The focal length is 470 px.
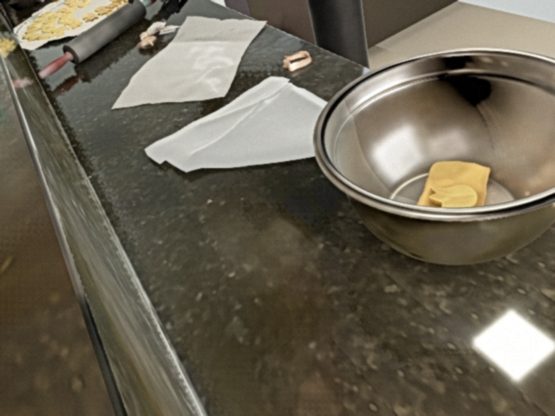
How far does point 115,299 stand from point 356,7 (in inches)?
39.23

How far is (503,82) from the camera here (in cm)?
49.2

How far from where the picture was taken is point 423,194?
0.51 metres

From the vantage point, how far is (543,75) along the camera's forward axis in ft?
1.51

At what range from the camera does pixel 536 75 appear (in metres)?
0.47

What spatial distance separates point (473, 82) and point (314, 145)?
0.675 feet

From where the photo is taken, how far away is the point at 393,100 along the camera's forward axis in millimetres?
532

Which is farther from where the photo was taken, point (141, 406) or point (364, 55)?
point (364, 55)

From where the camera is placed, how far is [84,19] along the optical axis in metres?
1.37

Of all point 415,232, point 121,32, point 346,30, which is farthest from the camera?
point 121,32

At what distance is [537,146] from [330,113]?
21.9 cm

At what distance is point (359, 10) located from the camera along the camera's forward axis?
112.4 centimetres

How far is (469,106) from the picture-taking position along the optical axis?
0.53m

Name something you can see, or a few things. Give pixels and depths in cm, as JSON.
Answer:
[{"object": "tan tulip cookie cutter", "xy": [296, 65], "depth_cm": 83.6}, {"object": "grey rolling pin", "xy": [116, 28], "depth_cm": 117.5}, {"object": "small knotted bag", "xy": [152, 41], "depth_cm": 108.1}, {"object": "creased white sheet", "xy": [271, 113], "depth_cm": 73.0}, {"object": "flat greyish-white sheet", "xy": [166, 76], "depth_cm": 94.7}]

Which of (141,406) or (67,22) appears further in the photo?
(67,22)

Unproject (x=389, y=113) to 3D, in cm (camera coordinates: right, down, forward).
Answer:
(13.0, -11.0, 53.9)

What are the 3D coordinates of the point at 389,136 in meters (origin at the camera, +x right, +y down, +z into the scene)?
(0.133, -0.085, 0.553)

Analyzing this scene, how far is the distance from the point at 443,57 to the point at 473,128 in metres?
0.09
